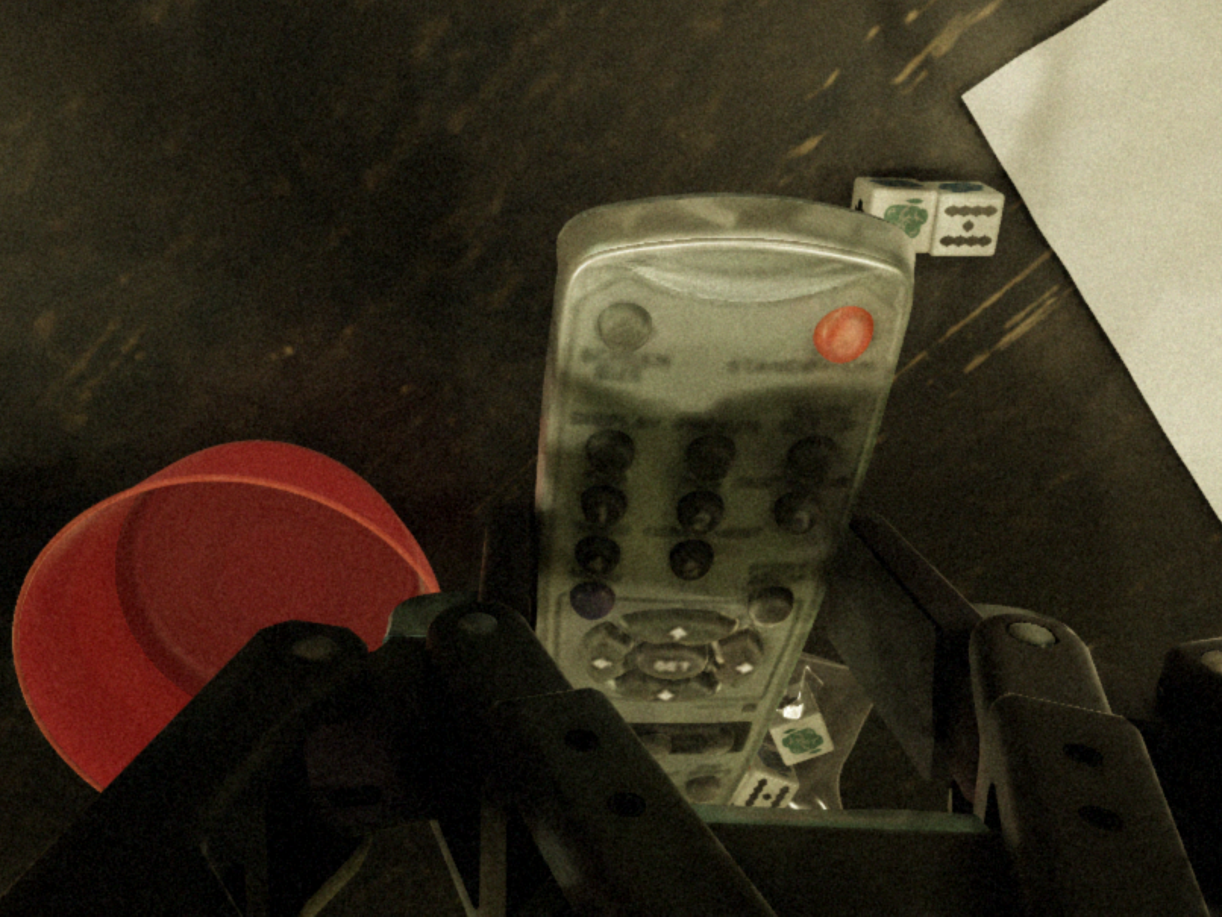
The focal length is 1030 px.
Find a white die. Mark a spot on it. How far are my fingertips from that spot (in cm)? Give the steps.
Where the fingertips would meet: pixel (677, 555), depth ≈ 16.8 cm
White die: pixel (954, 228), depth ≈ 25.2 cm
Forward = object depth - fingertip depth = 25.2 - 16.8 = 8.4 cm
Right of the fingertips ≈ 8.4 cm
Down from the fingertips ≈ -6.2 cm
Total distance = √(forward² + right² + down²) = √(8.4² + 8.4² + (-6.2)²) = 13.4 cm
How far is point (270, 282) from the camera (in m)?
0.282
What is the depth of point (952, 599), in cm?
13.3
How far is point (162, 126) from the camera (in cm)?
26.7
